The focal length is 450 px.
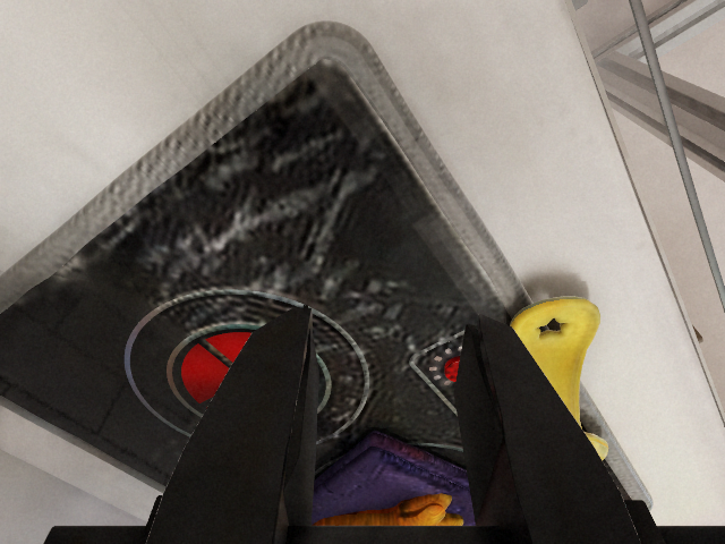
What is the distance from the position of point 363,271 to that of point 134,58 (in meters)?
0.082

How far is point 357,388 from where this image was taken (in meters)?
0.175

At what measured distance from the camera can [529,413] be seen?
6.8cm

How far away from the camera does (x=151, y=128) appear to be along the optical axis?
11.9cm

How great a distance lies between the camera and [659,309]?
0.158 metres

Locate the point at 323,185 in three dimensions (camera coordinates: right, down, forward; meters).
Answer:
(-0.011, -0.024, 0.125)

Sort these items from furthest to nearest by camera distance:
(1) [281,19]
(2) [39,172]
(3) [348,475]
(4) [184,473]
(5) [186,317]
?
(3) [348,475] > (5) [186,317] > (2) [39,172] > (1) [281,19] > (4) [184,473]

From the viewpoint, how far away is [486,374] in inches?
3.07

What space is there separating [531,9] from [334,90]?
0.049m

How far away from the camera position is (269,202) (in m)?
0.128

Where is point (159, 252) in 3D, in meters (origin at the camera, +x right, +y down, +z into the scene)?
(-0.062, -0.006, 0.137)

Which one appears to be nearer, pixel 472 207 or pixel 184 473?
pixel 184 473

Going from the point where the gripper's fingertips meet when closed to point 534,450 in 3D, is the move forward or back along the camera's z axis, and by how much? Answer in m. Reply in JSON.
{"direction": "back", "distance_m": 0.035}

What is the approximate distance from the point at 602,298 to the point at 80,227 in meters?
0.166

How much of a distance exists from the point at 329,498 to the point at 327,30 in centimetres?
18.7

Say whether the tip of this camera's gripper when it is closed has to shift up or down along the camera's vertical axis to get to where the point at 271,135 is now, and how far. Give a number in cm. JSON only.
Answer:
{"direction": "up", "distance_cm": 5.3}

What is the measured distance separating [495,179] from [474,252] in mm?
22

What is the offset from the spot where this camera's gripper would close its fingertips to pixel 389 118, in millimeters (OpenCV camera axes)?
(2, -56, 16)

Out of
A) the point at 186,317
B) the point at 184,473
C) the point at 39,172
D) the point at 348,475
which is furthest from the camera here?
the point at 348,475

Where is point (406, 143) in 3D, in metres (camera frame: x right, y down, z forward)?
(0.011, -0.033, 0.118)

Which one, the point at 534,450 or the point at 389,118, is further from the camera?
the point at 389,118

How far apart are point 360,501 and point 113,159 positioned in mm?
172

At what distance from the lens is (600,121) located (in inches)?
4.69

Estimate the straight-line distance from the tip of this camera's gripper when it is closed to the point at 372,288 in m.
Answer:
0.050

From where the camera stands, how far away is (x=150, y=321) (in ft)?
0.505

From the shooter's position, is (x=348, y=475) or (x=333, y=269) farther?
(x=348, y=475)

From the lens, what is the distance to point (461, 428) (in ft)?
0.309
